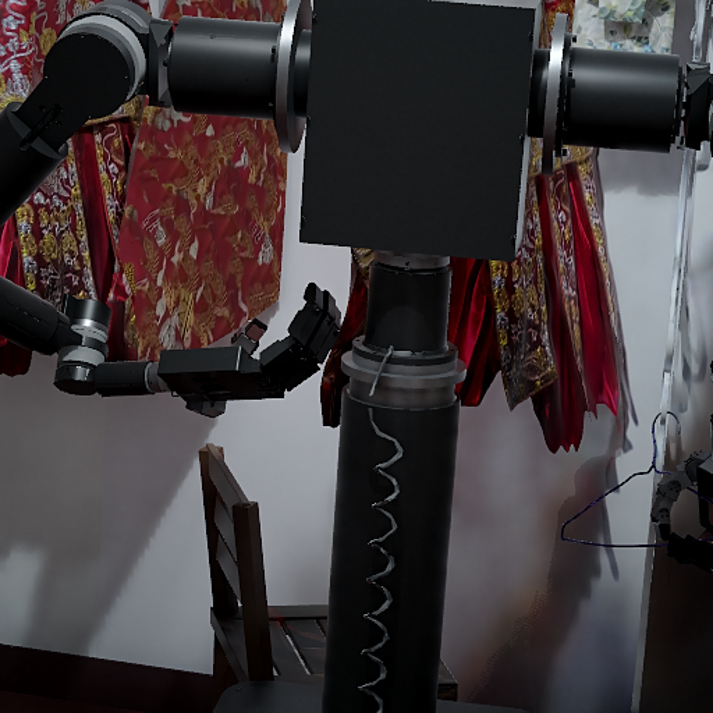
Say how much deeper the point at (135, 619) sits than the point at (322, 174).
1.31 m
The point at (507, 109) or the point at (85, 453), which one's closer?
The point at (507, 109)
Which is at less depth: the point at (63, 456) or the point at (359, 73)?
The point at (359, 73)
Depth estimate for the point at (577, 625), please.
3.99 m
